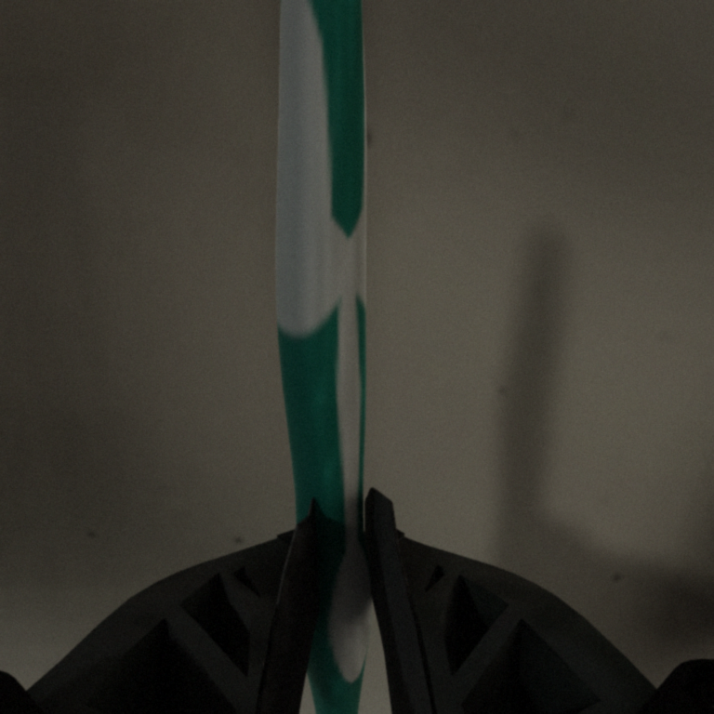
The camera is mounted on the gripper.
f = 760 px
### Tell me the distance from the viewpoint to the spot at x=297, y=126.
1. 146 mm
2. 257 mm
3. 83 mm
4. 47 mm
3

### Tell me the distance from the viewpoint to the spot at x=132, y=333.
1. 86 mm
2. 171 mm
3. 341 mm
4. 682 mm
2

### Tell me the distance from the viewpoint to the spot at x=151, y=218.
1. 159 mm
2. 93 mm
1

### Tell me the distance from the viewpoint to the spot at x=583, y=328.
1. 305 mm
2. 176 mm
2

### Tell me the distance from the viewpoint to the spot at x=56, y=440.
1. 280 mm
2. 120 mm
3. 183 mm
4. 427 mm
3

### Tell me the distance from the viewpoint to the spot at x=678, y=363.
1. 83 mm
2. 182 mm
2

